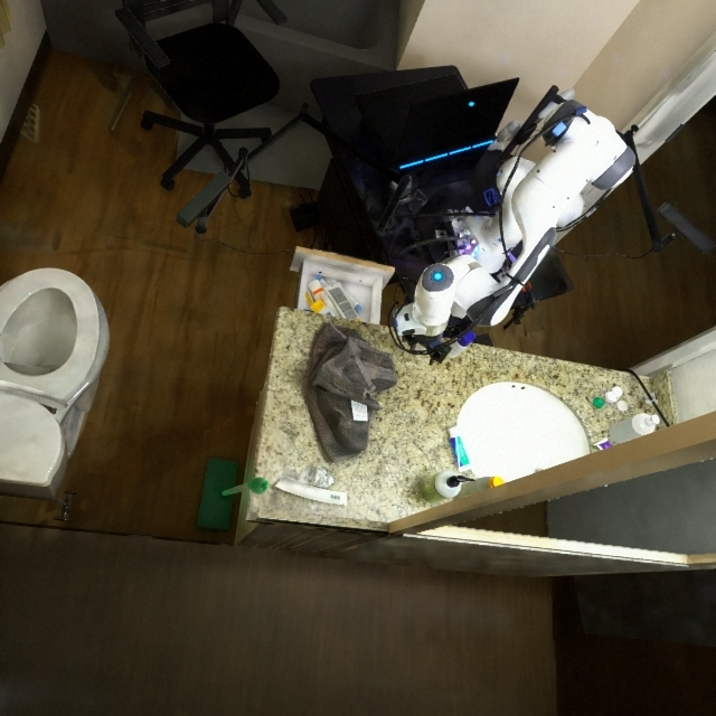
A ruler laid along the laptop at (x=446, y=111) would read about 1.5 ft.
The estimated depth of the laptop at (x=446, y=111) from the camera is 5.8 ft.
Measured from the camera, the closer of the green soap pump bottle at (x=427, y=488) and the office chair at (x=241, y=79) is the green soap pump bottle.
